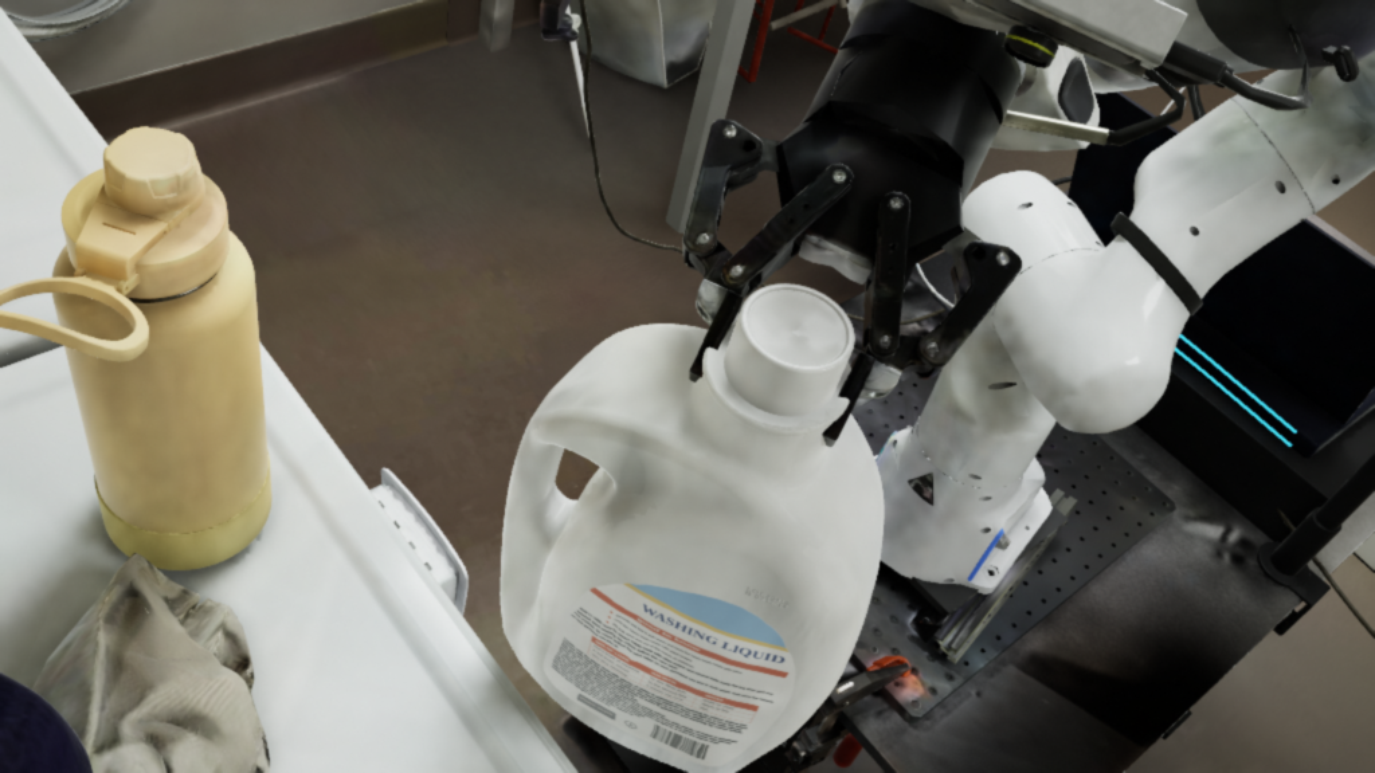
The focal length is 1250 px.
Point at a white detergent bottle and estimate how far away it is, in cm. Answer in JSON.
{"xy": [682, 627], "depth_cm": 56.2}
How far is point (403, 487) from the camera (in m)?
1.10
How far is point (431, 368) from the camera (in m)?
2.33
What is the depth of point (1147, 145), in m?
1.31
